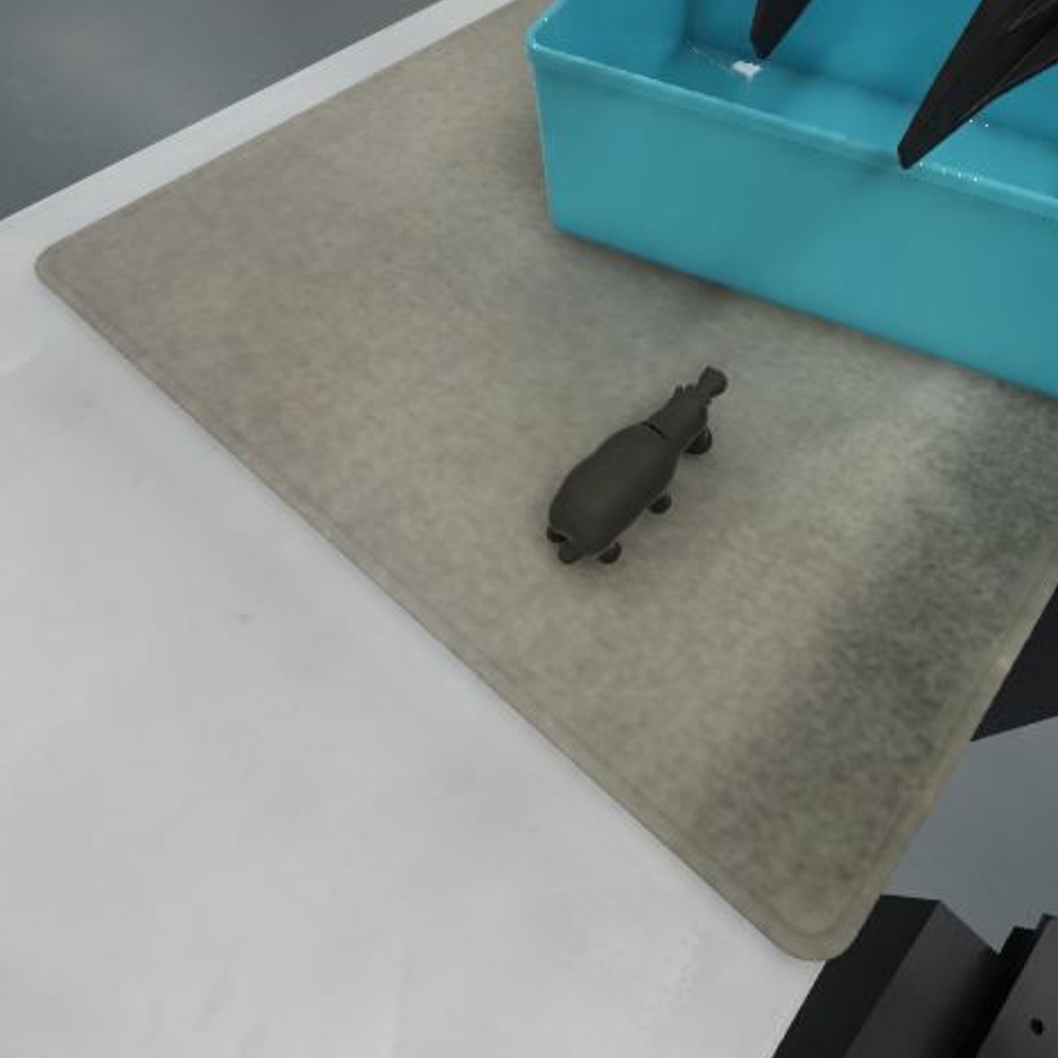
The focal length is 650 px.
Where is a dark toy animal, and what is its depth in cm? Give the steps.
Position in the image: (638, 451)
Opposite edges: (558, 550), (727, 380)
Size in the image = sqrt((727 - 558)^2 + (550 - 380)^2) = 240 px
Actual size: about 10.2 cm
Distance = focal length * actual size / size in the image = 650 * 10.2 / 240 = 27.6 cm
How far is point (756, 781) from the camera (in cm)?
24.3
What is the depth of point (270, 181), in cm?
38.3
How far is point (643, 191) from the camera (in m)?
0.325
